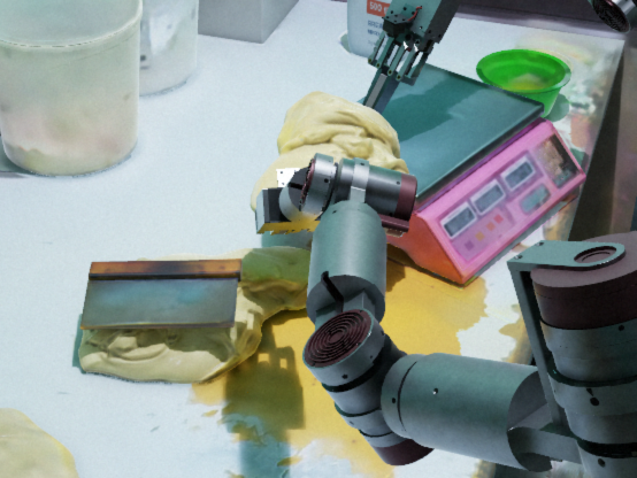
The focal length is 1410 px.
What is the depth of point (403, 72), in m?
1.967
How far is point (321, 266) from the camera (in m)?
1.302
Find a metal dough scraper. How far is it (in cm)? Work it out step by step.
Location: (176, 285)
Endpoints: (85, 295), (236, 293)
Apparent size = sqrt((236 - 85)^2 + (295 - 293)^2) = 151 px
Actual size: about 19.8 cm
Depth = focal length * actual size / apparent size = 1410 * 19.8 / 151 = 184.9 cm
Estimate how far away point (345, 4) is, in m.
2.707
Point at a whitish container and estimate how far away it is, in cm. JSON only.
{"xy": [76, 102], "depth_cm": 213.1}
